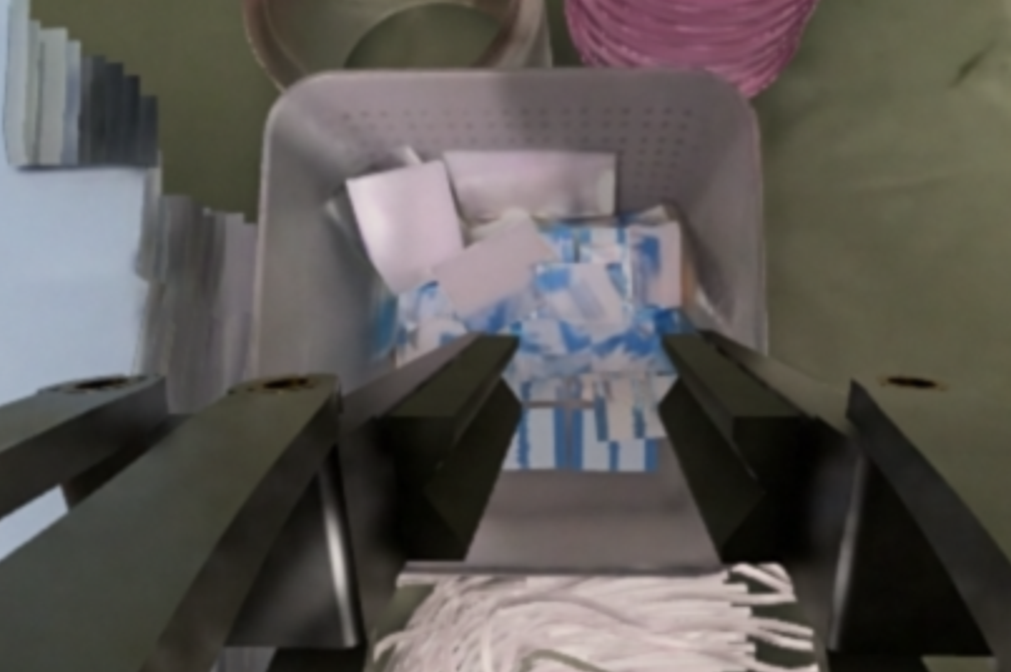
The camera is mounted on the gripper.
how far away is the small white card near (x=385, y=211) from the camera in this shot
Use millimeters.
173 mm

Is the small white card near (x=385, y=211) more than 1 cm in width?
Yes

